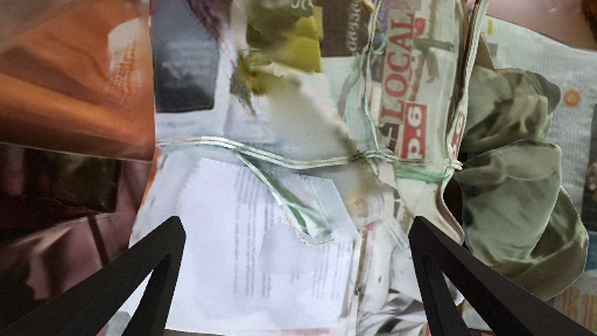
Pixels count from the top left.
<question>From the spot at pixel x=105, y=186, how far is the spot at pixel x=160, y=240? In millimetres, please.</question>
<answer>1178 mm</answer>
<question>Give an estimate of the distance between the spot at pixel x=405, y=312 and the spot at pixel x=254, y=239. In millimetres, please.</question>
<answer>166 mm</answer>
<question>distance from camera to the spot at pixel x=254, y=239? In millimetres, please.</question>
<answer>259 mm</answer>
<question>Which is further into the scene, the spot at pixel x=134, y=273 or the spot at pixel x=105, y=186?</question>
<answer>the spot at pixel x=105, y=186</answer>
<question>Tell me which of the spot at pixel x=295, y=156 and the spot at pixel x=160, y=240 sits nearer to the lens.</question>
<answer>the spot at pixel x=160, y=240</answer>
<question>How far into the scene is the spot at pixel x=405, y=312, counting from the camera? In millimetres, please.</question>
<answer>272 mm</answer>
